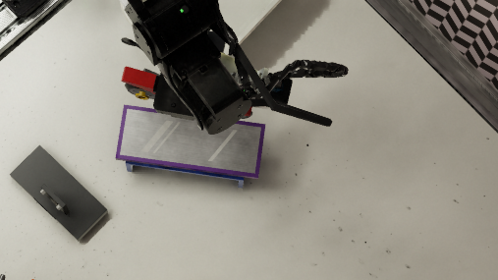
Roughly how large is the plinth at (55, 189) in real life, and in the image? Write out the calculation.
Physical span ≈ 12.3 cm
Edge pixels: (24, 160), (93, 225)
Span in the image = √((93 − 24)² + (225 − 160)²) = 95 px
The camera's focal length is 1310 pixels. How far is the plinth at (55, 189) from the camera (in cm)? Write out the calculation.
Depth = focal length × physical span / span in the image = 1310 × 12.3 / 95 = 169.6 cm
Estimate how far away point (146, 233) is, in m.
1.675
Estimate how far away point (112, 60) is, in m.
1.722
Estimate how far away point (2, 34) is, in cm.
173.3
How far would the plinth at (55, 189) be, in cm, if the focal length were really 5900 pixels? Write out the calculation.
Depth = focal length × physical span / span in the image = 5900 × 12.3 / 95 = 763.9 cm
